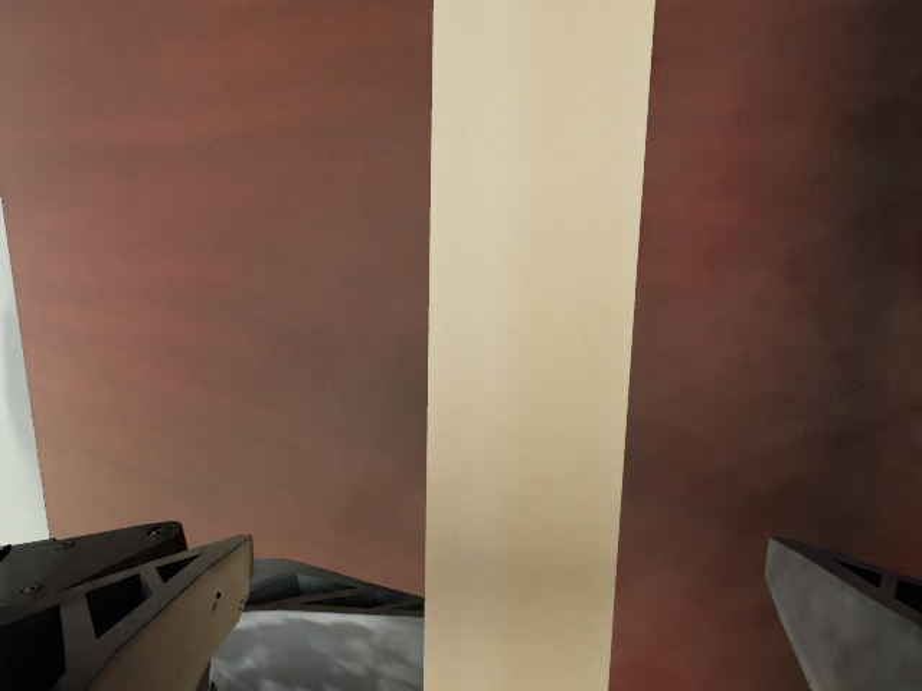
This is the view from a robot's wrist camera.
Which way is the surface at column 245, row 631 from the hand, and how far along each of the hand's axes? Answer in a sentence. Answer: The move that takes the tool tip to the surface at column 245, row 631, in its own frame, is 3.9 centimetres to the left, 3.9 centimetres down and 5.0 centimetres forward.
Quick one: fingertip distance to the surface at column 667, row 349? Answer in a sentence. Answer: The surface at column 667, row 349 lies roughly 18.2 centimetres from the fingertips.
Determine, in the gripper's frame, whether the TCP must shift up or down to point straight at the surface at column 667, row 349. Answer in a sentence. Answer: To aim directly at the surface at column 667, row 349, the end effector must shift, in its own frame, down.
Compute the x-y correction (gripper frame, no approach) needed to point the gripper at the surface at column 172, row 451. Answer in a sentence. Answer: In the tool frame, pointing the fingers straight at the surface at column 172, row 451 calls for a shift of 14.0 centimetres to the left and 13.3 centimetres down.
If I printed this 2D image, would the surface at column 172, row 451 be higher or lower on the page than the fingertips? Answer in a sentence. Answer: The surface at column 172, row 451 is higher in the 2D image.
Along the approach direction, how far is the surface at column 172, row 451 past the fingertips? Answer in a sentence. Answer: The forward distance from the fingertips along the gripper's pointing direction to the surface at column 172, row 451 is 36.2 centimetres.
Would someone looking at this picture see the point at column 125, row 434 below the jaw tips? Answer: No.
